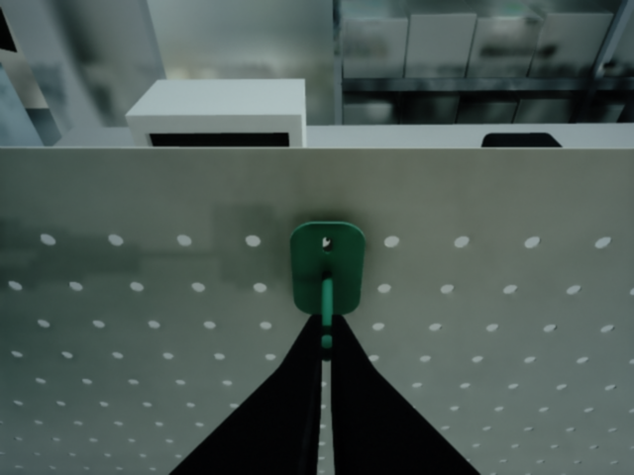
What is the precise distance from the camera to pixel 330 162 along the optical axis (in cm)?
12.5

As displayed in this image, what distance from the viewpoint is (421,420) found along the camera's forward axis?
6.3cm

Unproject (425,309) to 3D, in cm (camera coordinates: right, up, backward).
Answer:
(4.7, -3.1, -17.1)

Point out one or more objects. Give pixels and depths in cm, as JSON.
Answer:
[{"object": "green hook", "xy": [326, 288], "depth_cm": 12.7}]

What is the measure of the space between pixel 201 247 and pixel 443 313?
10.6cm

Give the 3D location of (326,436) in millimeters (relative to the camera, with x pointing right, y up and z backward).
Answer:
(6, -131, -258)

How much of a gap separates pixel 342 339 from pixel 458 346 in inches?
4.60

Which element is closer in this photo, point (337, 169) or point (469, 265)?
point (337, 169)

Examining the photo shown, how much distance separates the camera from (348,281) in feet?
0.447

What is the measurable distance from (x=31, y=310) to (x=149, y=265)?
0.223ft

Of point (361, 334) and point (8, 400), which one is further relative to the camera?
point (8, 400)

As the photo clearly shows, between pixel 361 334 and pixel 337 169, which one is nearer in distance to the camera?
pixel 337 169

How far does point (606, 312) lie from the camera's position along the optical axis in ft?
0.559

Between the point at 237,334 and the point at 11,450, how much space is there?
0.760 feet

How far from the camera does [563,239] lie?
0.472ft

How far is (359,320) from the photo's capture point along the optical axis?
177 mm

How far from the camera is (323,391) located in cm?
21.9

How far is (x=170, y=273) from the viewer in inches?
6.26
